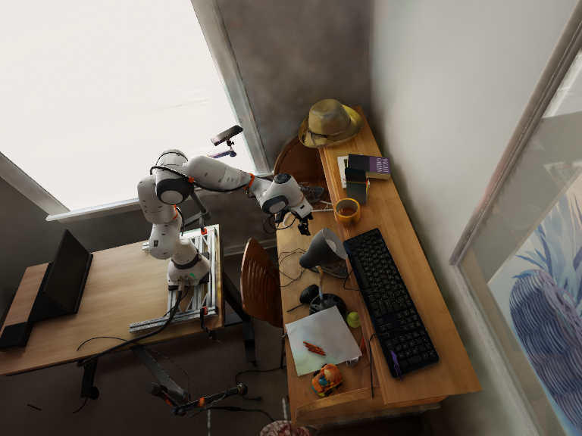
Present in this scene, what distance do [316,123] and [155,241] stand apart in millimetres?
847

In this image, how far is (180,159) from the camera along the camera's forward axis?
1.084 meters

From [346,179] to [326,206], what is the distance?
65.3cm

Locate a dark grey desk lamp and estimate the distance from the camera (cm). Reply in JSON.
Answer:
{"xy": [320, 255], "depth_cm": 99.0}

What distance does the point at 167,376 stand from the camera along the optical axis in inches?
52.57

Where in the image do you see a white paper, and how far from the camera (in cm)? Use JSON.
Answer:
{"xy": [316, 331], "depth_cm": 130.7}

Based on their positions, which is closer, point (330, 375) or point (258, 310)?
point (330, 375)

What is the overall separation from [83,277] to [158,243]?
0.797 m

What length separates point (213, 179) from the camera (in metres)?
1.068

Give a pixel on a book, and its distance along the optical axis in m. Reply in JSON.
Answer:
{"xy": [371, 169], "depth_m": 1.219}

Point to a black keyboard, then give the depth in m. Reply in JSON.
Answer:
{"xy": [417, 350], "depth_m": 0.829}

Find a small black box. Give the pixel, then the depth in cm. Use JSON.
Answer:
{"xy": [15, 337], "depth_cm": 150.7}

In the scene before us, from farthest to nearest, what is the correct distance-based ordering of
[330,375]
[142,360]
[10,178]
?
1. [10,178]
2. [142,360]
3. [330,375]

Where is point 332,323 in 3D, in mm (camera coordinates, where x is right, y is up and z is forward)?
(168, -431, 1266)

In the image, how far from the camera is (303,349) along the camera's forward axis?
1.303 metres

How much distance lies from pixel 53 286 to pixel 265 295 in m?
1.005

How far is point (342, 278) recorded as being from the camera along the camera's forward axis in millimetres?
1459

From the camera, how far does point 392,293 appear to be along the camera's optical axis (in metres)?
0.928

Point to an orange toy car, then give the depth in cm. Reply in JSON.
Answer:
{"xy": [332, 374], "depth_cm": 117.8}

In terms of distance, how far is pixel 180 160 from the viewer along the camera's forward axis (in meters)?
1.081

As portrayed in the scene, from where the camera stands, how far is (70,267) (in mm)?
1597

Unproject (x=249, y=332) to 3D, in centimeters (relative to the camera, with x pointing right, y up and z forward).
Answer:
(-26.7, -74.1, 200.4)

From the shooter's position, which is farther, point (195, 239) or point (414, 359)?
point (195, 239)
